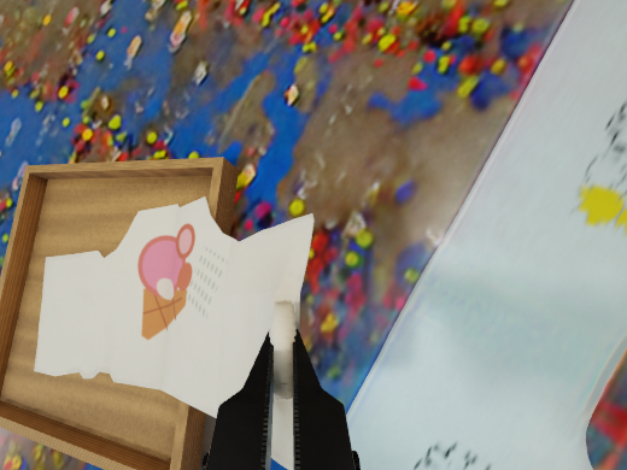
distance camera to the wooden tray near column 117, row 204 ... 10.3 inches
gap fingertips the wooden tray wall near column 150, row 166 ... 7.8 inches
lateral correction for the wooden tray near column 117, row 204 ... Left
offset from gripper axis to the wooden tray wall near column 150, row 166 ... 4.5 inches to the left; 0.9 inches up
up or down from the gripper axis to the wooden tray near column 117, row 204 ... Down
